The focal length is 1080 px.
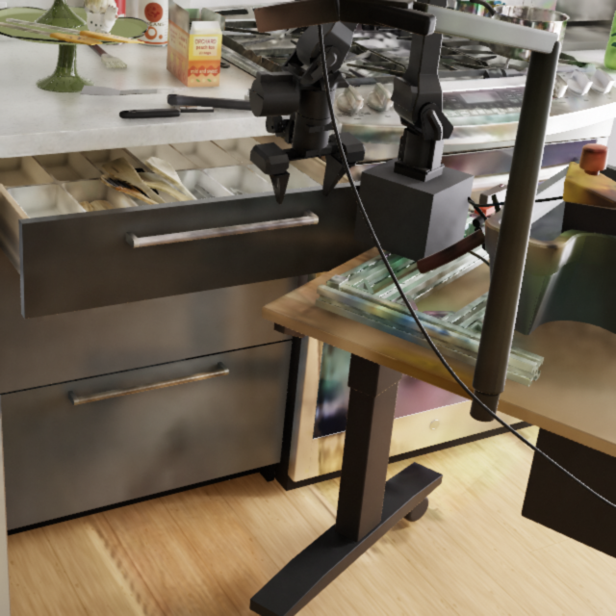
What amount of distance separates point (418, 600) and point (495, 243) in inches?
37.73

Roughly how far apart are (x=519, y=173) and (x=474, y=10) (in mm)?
1349

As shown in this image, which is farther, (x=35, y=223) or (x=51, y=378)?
(x=51, y=378)

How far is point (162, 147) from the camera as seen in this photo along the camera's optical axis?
2.213 meters

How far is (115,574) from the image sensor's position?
219.5 cm

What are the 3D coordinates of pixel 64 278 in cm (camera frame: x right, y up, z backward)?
(-37.8, 4.5, -167.5)

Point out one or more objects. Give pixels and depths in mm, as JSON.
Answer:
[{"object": "wooden spatula", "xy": [123, 189], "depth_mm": 1928}, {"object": "drawer", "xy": [232, 422], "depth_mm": 2356}, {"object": "orange box", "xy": [185, 59], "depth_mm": 2159}]

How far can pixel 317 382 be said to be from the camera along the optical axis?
2.357 metres

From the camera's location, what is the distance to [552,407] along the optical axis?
147.7 cm

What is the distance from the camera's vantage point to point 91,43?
1901mm

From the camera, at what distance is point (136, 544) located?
89.89 inches

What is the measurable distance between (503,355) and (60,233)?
696mm

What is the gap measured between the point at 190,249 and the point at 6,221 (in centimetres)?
30.4

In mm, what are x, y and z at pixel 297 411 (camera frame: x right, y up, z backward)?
(-22, -228, -2386)

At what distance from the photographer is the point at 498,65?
2.546 meters

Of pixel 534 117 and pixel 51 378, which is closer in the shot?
pixel 534 117

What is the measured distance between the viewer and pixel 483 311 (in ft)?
5.430

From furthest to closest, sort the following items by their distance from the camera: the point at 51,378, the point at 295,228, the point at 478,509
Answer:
the point at 478,509 → the point at 51,378 → the point at 295,228
